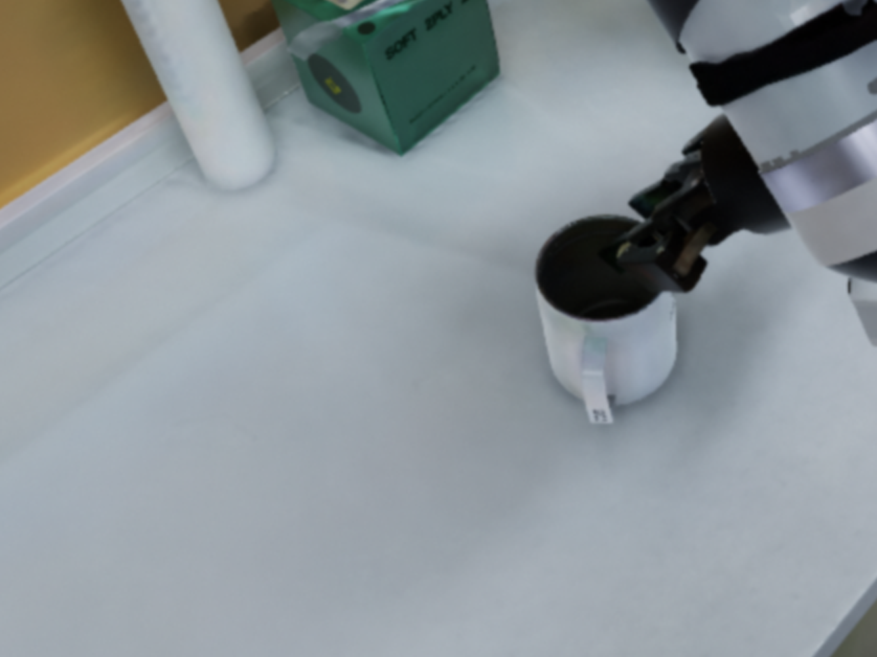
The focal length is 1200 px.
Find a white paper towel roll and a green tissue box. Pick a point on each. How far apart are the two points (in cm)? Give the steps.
White paper towel roll: at (217, 79), depth: about 84.2 cm
Green tissue box: at (443, 46), depth: about 90.7 cm
Difference across the image: about 15.2 cm
Depth difference = 90.7 - 84.2 = 6.5 cm
Straight-line distance = sqrt(difference across the image^2 + depth difference^2) = sqrt(15.2^2 + 6.5^2) = 16.5 cm
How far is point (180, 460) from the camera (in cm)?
76.8
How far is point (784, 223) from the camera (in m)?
0.628
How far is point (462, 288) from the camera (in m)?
0.842
